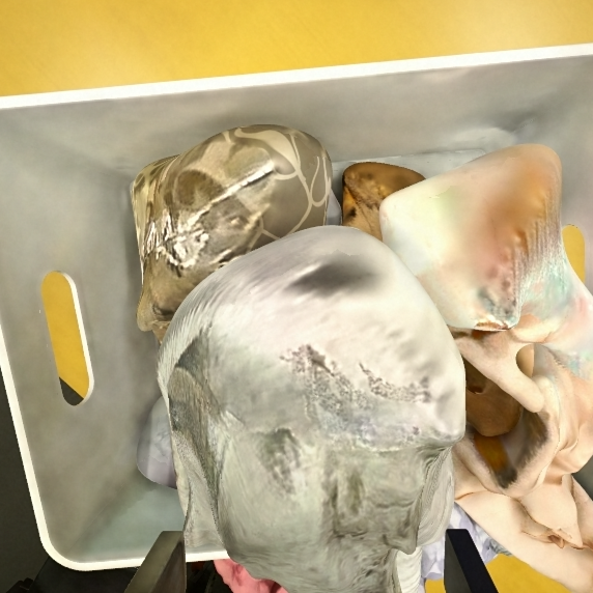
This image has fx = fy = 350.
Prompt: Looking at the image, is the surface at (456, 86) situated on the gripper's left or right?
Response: Right

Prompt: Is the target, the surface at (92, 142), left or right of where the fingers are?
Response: Left

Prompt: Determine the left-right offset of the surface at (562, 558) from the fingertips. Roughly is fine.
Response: Right: 16 centimetres

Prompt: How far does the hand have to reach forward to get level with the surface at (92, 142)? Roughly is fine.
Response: Around 14 centimetres

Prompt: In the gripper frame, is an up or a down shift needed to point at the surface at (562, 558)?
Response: Down

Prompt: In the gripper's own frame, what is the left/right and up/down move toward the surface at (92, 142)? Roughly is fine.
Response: Left: 16 centimetres; up: 18 centimetres

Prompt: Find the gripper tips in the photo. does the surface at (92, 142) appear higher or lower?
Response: Higher

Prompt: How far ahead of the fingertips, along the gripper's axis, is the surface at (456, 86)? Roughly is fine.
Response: Around 11 centimetres

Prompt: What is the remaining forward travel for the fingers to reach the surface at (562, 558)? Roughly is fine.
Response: Around 9 centimetres

